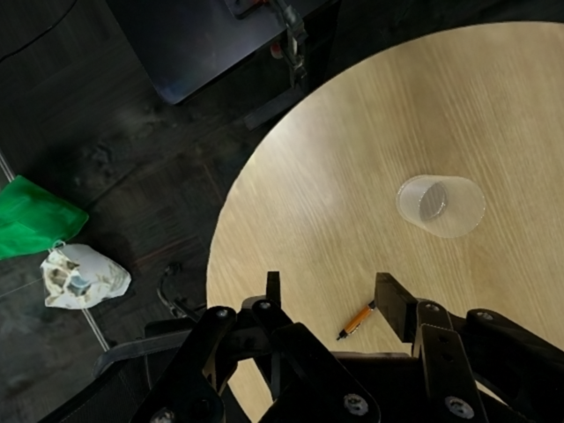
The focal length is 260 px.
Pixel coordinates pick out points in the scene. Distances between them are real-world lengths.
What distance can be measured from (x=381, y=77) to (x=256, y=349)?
43.6cm

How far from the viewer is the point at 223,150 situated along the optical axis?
1174 mm

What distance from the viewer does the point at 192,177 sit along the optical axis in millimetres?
1205

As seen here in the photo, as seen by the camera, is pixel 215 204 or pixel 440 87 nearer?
pixel 440 87

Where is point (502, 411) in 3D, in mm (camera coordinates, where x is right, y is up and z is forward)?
(60, -54, 75)

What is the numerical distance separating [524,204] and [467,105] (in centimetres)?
18.1

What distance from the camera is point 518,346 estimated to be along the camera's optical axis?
0.325ft

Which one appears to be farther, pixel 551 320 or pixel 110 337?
pixel 110 337

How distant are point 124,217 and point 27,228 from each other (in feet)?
1.184

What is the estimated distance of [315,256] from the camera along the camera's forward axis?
471 millimetres

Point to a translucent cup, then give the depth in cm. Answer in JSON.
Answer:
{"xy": [458, 207], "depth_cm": 40.2}

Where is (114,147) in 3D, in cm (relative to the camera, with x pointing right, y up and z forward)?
(-80.8, 30.7, 120.5)

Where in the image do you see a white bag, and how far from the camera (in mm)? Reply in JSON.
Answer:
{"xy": [87, 284], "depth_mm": 1186}

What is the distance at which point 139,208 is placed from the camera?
124.8 cm

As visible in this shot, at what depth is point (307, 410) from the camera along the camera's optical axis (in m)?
0.072

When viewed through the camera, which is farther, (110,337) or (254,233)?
(110,337)

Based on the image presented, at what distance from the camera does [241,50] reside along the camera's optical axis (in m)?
0.350

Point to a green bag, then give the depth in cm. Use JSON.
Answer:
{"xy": [11, 227], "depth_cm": 101.2}

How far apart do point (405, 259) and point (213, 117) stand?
1.000 meters

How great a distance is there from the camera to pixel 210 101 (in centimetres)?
114.2
